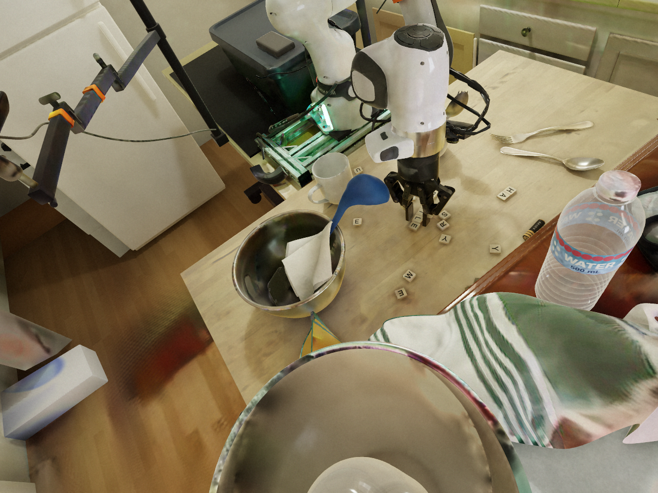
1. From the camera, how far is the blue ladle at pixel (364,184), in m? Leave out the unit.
0.644
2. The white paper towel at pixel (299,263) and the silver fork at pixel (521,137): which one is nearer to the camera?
white paper towel
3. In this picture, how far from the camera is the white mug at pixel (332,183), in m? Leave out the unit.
0.795
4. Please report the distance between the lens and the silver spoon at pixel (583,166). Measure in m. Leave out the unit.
0.747
